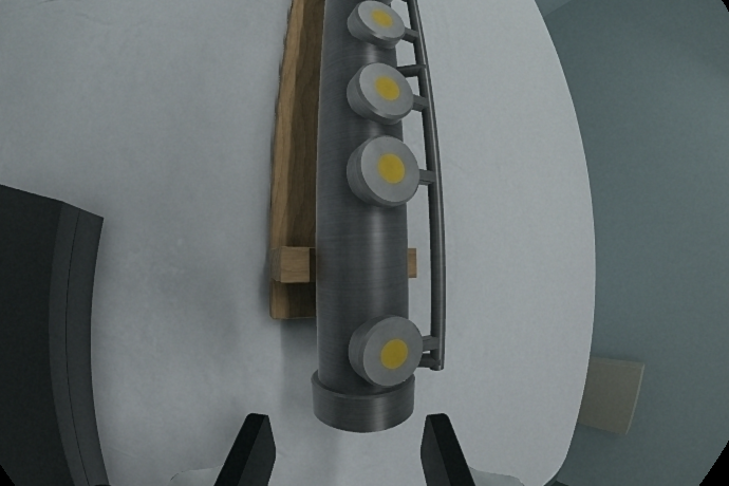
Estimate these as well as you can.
I'd like the distance from the camera to the spot at pixel (298, 30).
I'd say 13.2 cm.
Need depth of the spot at pixel (116, 224) from the camera.
9.6 cm.
How far the fingers are from the spot at pixel (496, 80)?
Close to 26.2 cm.
If I want the fingers aimed exactly at the spot at pixel (116, 224), how do I shift them without going forward?
9.8 cm left and 6.5 cm up, roughly.
need to line up on the spot at pixel (298, 30), how much each way
Just 2.8 cm left and 16.5 cm up.
